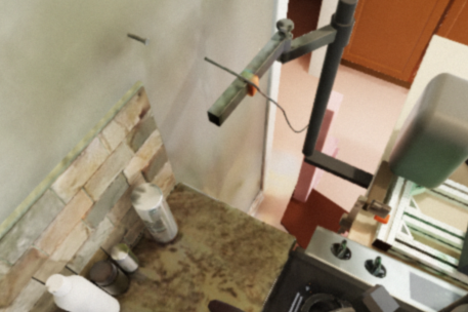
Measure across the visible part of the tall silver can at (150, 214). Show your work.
True size: about 5.1 cm
Edges: (141, 219), (167, 206)
Size in pixels = sqrt((167 - 141)^2 + (219 - 206)^2) = 29 px
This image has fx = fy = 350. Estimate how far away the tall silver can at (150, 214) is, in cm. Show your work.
Depth = focal length * true size / size in pixels = 350 * 5.1 / 29 = 61.6 cm
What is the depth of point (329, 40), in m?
0.626
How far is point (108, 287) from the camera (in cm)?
62.1
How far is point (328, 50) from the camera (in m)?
0.665
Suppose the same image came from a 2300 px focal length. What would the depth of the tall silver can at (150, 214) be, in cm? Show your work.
Depth = focal length * true size / size in pixels = 2300 * 5.1 / 29 = 404.5 cm
